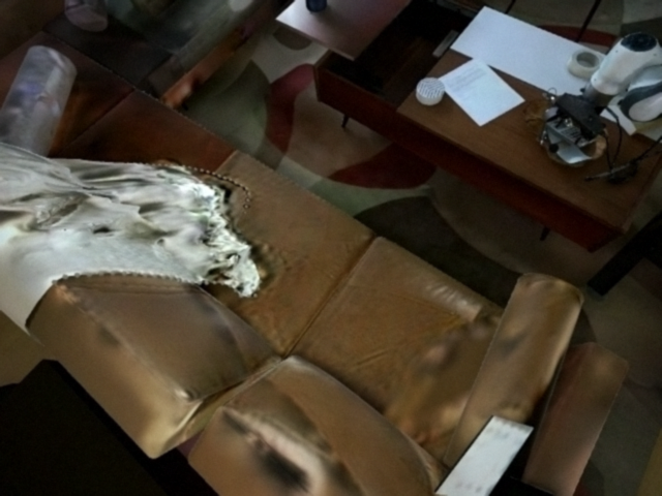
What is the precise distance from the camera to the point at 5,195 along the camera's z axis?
0.959 m

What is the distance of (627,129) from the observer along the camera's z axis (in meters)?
1.333

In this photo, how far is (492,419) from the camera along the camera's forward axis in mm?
848

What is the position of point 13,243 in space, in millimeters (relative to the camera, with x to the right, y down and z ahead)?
(-757, -11, 884)

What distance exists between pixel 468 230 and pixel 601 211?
0.528m

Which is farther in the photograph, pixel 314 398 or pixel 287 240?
pixel 287 240

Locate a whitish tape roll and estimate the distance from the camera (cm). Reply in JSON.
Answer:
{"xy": [595, 60], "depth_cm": 143.8}

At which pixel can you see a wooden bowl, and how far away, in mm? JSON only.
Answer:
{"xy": [590, 151], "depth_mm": 1284}

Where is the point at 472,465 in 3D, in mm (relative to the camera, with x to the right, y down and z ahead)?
(314, 484, 824)

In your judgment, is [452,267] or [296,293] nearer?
[296,293]

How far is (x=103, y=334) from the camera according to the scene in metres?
0.805

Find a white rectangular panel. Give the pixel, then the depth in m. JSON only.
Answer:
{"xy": [501, 437], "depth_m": 0.838}

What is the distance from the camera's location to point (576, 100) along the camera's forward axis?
1.049m

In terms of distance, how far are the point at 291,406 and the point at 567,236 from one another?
3.929ft

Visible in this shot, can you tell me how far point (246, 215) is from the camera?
130.3 centimetres

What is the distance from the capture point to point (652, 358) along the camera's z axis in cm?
142.9

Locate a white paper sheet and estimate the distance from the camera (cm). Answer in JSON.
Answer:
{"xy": [476, 92], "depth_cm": 145.5}

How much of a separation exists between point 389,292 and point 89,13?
177.1 centimetres

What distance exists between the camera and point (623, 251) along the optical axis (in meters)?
1.458

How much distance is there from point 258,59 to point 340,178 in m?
0.963

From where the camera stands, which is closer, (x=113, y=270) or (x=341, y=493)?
(x=341, y=493)
